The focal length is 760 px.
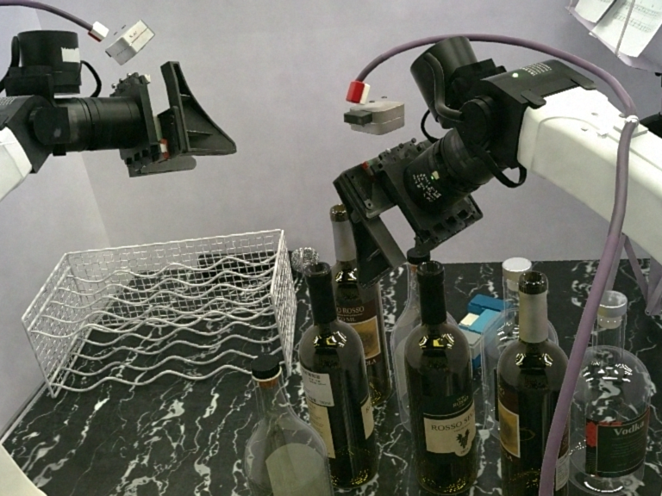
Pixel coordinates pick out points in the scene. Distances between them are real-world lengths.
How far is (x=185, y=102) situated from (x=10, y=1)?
8.27 inches

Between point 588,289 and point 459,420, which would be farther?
point 588,289

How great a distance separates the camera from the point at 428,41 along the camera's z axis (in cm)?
71.6

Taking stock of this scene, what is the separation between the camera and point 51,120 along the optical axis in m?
0.719

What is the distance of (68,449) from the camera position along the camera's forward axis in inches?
41.74

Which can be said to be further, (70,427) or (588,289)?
(588,289)

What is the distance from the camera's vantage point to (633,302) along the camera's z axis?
3.905ft

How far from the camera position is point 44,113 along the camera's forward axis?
27.91 inches

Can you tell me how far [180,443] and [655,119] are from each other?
2.525 feet

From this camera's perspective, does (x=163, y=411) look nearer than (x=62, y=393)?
Yes

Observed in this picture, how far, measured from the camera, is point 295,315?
4.205 ft

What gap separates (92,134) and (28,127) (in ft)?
0.339

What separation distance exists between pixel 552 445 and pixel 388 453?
590 mm

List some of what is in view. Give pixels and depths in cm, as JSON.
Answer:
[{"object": "dark wine bottle", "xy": [339, 386], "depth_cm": 84.8}, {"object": "white wire wine rack", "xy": [283, 251], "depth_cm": 122.1}, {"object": "clear bottle", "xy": [279, 450], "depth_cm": 76.0}]

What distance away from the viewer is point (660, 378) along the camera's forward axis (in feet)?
3.365

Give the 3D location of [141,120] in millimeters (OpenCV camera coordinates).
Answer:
(-204, -138, 821)

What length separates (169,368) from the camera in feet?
3.939

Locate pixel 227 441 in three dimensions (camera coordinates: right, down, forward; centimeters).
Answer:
(-14.0, 26.3, 103.0)
